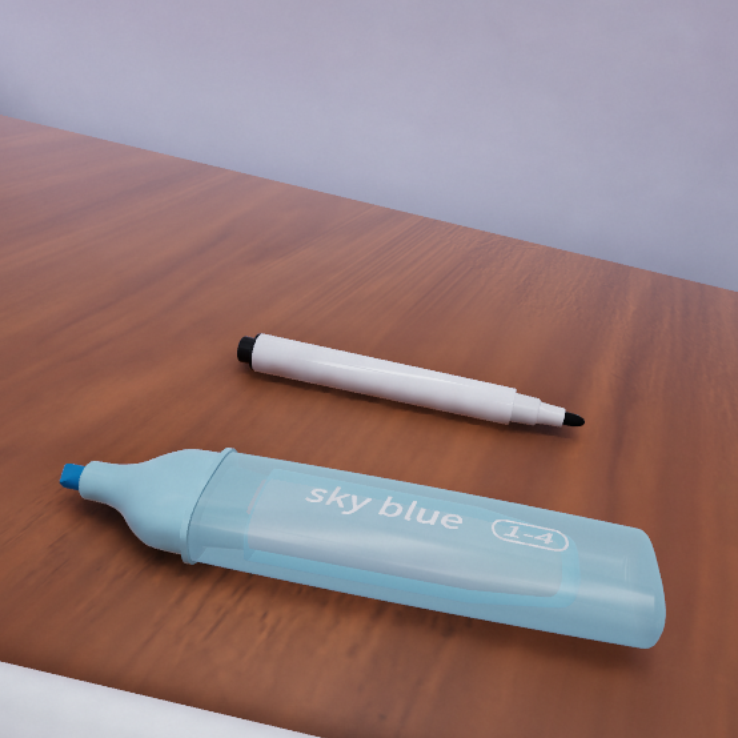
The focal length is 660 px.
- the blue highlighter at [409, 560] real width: 22mm
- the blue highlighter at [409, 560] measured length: 106mm
